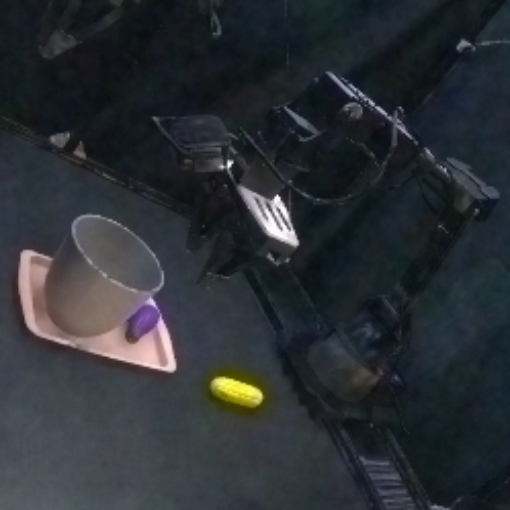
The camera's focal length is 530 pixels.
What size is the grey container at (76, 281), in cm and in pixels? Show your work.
Real size ≈ 14.8 cm
Edge pixels: (51, 320), (136, 235)
Size in pixels = sqrt((136 - 51)^2 + (320 - 235)^2) = 120 px
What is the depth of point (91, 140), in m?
1.009
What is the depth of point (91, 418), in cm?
52.5
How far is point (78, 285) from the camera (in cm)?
55.7
